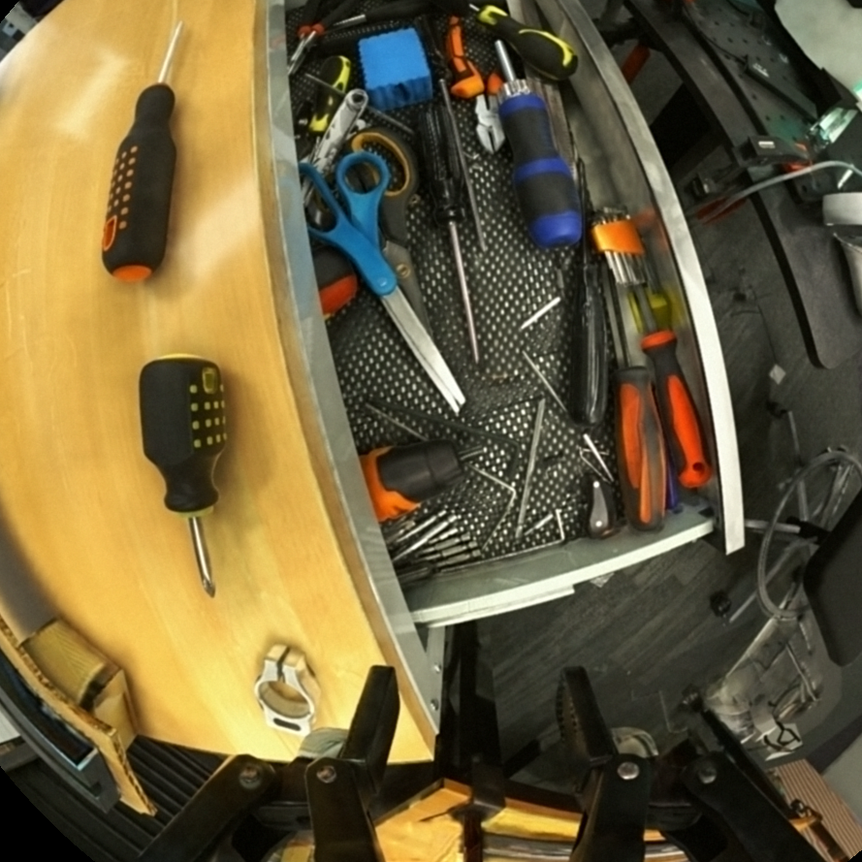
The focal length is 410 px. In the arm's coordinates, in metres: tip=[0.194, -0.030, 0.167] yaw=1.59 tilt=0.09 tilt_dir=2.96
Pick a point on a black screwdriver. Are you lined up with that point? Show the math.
Black screwdriver: pixel (152, 165)
Going straight down, the gripper lands at: (470, 518)
Offset right in the picture ~ -0.140 m
Offset up in the picture ~ 0.193 m
Picture right, in the arm's axes = (cos(yaw), sin(yaw)) = (cos(1.59), sin(1.59)) = (-0.019, 1.000)
Picture up, in the arm's axes = (-sin(yaw), cos(yaw)) = (-1.000, -0.019)
Move = offset right * picture right + offset up * picture up = -0.140 * (-0.019, 1.000) + 0.193 * (-1.000, -0.019) = (-0.190, -0.144) m
Goal = tip + move = (0.194, -0.030) + (-0.190, -0.144) = (0.004, -0.174) m
Length of the move = sqrt((-0.190)**2 + (-0.144)**2) = 0.238 m
Lined up (within 0.02 m)? 0.238 >= 0.02, so no
